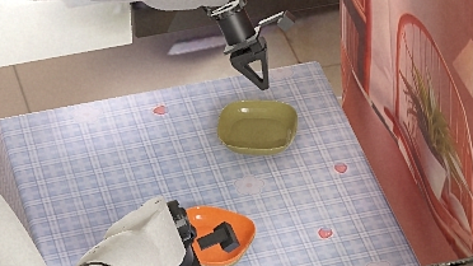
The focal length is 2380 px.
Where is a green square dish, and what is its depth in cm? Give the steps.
Pixel: (268, 125)
Endpoints: (217, 127), (297, 127)
Span in the image = 297 − 217 = 80 px
True span ≈ 14.6 cm
Distance = focal length × true span / span in the image = 2380 × 14.6 / 80 = 434.4 cm
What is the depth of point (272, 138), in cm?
437.2
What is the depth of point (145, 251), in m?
3.524
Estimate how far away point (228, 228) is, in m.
3.858
